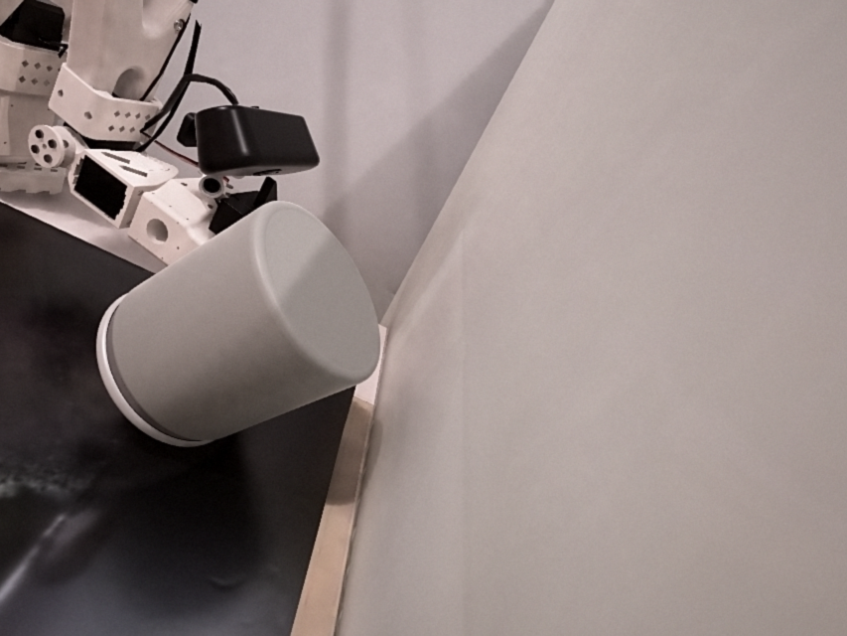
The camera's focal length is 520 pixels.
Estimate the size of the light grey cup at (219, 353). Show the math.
Real size: about 12.7 cm
Edges: (124, 415), (355, 266)
Size in pixels = sqrt((355 - 124)^2 + (415 - 266)^2) = 275 px
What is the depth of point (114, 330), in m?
0.231
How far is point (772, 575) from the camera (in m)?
0.066
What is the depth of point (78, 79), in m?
0.299
